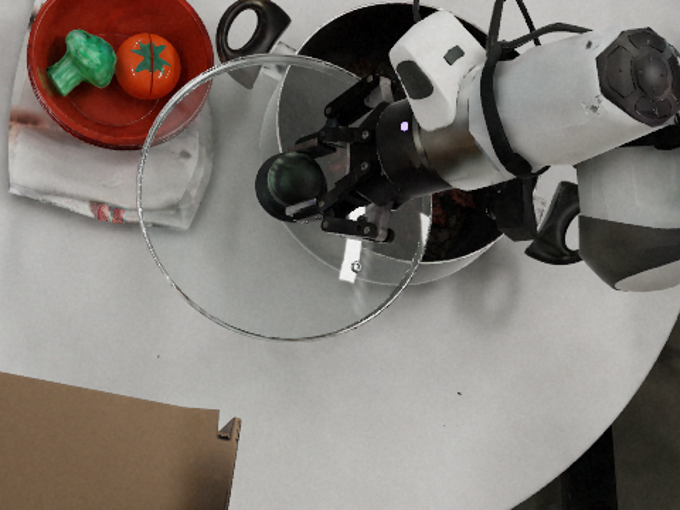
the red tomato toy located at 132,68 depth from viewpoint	5.5 ft.
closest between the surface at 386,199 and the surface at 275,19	The surface at 386,199.
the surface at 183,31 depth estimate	5.6 ft.
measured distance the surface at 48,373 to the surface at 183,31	1.1 ft.
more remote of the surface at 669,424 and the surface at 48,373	The surface at 669,424.
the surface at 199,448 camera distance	3.1 ft.
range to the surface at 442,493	5.6 ft.
